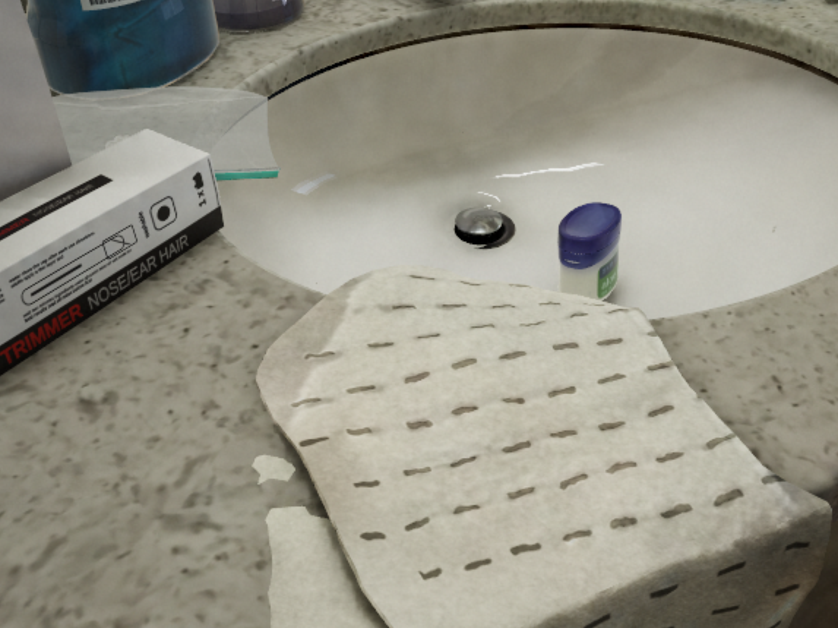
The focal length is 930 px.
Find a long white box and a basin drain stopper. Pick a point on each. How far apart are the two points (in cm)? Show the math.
Long white box: at (135, 233), depth ≈ 40.0 cm
Basin drain stopper: at (474, 229), depth ≈ 69.3 cm
Gap in the image plane ≈ 15.5 cm
Depth gap = 69.3 - 40.0 = 29.3 cm
Straight-line distance = sqrt(gap in the image plane^2 + depth gap^2) = sqrt(15.5^2 + 29.3^2) = 33.1 cm
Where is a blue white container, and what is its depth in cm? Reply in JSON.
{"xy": [578, 234], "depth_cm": 57.2}
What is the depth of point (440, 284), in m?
0.404
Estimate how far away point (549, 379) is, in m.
0.361
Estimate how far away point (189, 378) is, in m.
0.367
